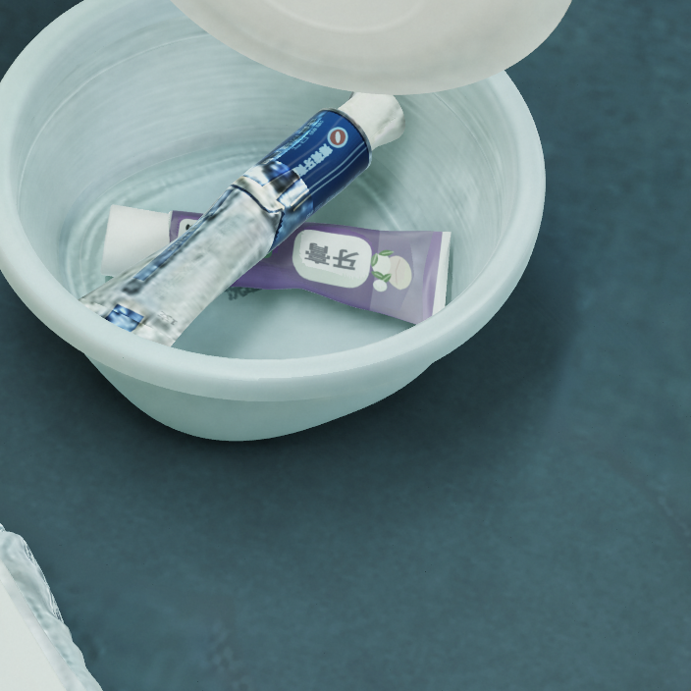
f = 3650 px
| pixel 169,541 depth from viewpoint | 5.5 ft |
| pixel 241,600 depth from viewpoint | 5.4 ft |
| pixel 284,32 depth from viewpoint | 5.2 ft |
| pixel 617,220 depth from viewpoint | 5.9 ft |
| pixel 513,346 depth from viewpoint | 5.7 ft |
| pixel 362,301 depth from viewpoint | 5.7 ft |
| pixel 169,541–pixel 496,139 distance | 0.8 ft |
